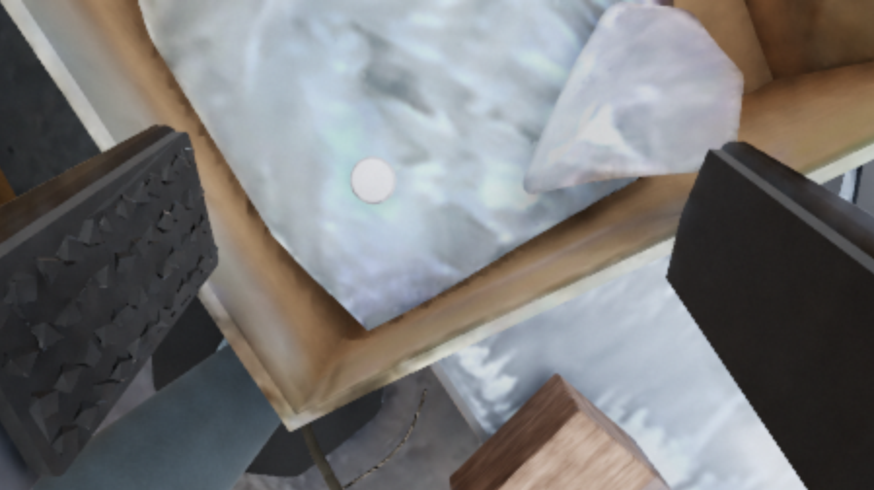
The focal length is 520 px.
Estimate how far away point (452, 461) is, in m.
1.137
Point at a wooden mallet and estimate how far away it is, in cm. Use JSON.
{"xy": [582, 463], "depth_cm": 24.2}
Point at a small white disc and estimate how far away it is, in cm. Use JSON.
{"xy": [378, 175], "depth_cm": 18.2}
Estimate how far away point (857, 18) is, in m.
0.186
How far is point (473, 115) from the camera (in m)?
0.186
